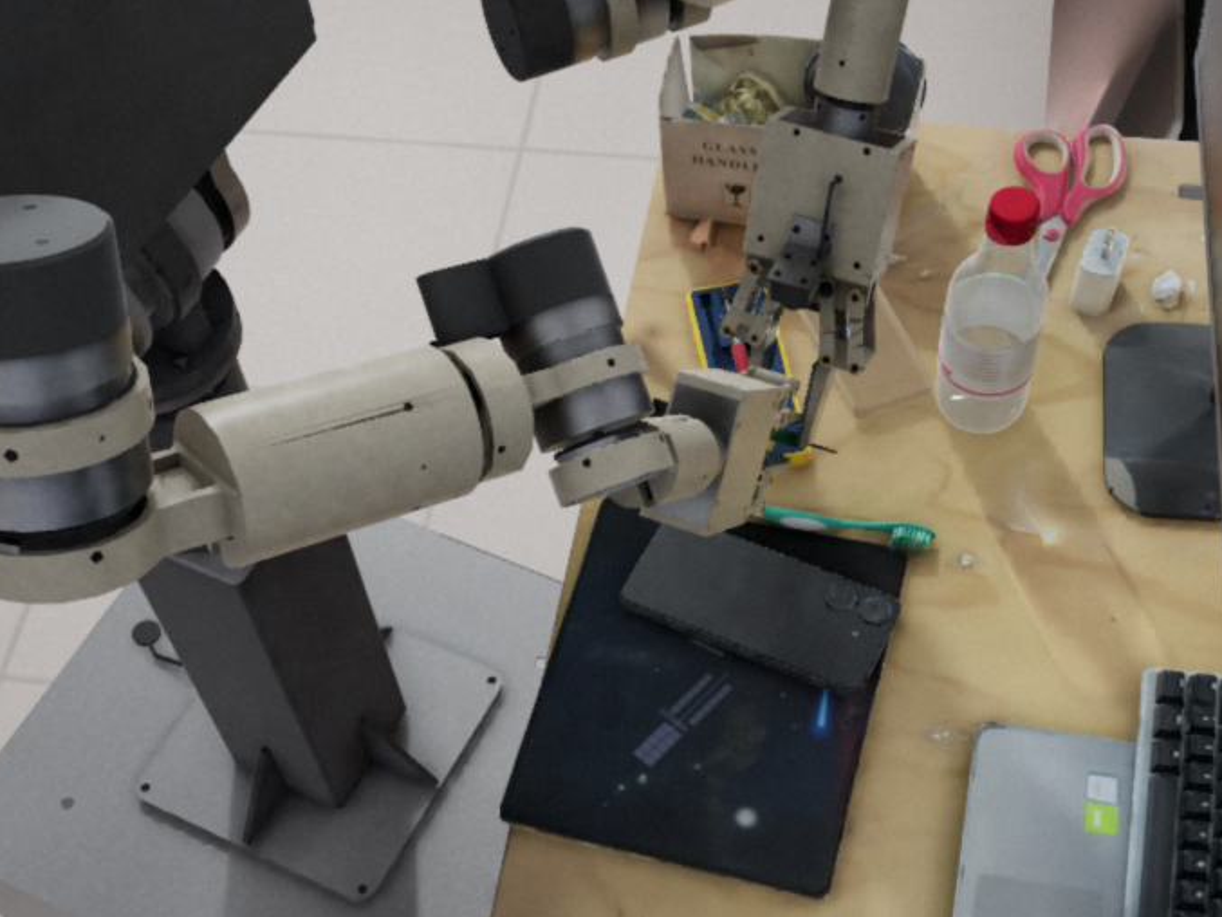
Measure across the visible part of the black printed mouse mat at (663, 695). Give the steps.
Physical span: about 21.4 cm
Edges: (548, 657), (858, 760)
Span in pixels = sqrt((858 - 548)^2 + (760 - 657)^2) = 327 px
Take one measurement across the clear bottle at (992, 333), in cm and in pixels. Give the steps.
Physical span: about 6.5 cm
Edges: (942, 324), (1039, 342)
Span in pixels = sqrt((1039 - 942)^2 + (342 - 324)^2) = 99 px
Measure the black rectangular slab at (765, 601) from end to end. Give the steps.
Physical span: about 17.3 cm
Edges: (642, 552), (880, 647)
Span in pixels = sqrt((880 - 642)^2 + (647 - 552)^2) = 256 px
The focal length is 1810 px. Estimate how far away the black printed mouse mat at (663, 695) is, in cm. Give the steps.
Distance from the camera = focal length * physical span / span in pixels = 1810 * 21.4 / 327 = 118.5 cm
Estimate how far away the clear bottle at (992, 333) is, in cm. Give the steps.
Distance from the camera = focal length * physical span / span in pixels = 1810 * 6.5 / 99 = 118.8 cm
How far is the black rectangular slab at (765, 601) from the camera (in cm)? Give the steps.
Distance from the camera = focal length * physical span / span in pixels = 1810 * 17.3 / 256 = 122.3 cm
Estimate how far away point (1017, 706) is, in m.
1.157
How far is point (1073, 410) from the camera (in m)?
1.276
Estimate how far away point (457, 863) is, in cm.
161.4
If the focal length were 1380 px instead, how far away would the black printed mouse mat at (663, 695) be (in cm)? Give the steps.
Distance from the camera = focal length * physical span / span in pixels = 1380 * 21.4 / 327 = 90.3 cm
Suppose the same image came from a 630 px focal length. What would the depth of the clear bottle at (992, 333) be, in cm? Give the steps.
Distance from the camera = focal length * physical span / span in pixels = 630 * 6.5 / 99 = 41.4 cm
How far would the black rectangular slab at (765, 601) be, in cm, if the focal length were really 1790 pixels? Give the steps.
Distance from the camera = focal length * physical span / span in pixels = 1790 * 17.3 / 256 = 121.0 cm
